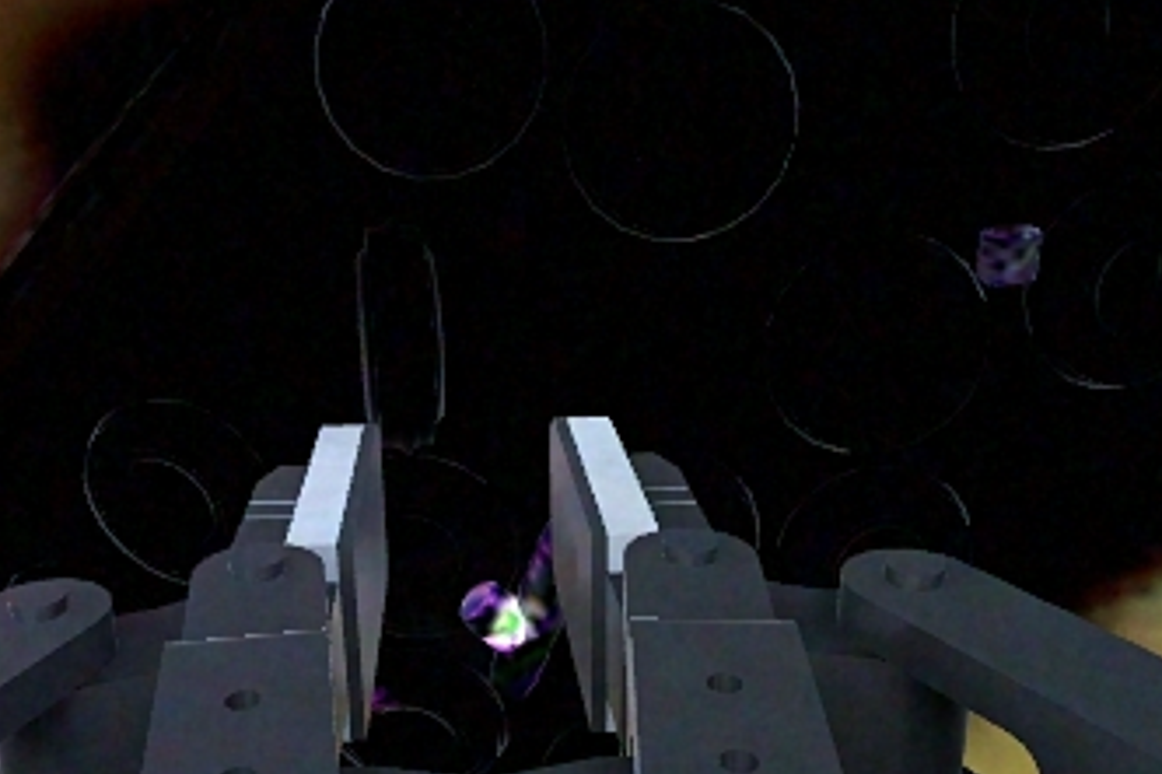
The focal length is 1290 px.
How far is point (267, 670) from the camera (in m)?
0.09
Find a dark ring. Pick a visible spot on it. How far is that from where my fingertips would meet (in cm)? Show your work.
Where the fingertips would meet: at (468, 516), depth ≈ 15.6 cm
Dark ring: at (603, 78), depth ≈ 27.5 cm
Forward = object depth − fingertip depth = 27.5 − 15.6 = 11.9 cm
Right of the fingertips ≈ 3.1 cm
Down from the fingertips ≈ -8.5 cm
Straight-line distance = √(forward² + right² + down²) = √(11.9² + 3.1² + (-8.5)²) = 14.9 cm
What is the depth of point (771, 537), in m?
0.33
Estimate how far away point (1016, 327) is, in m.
0.32
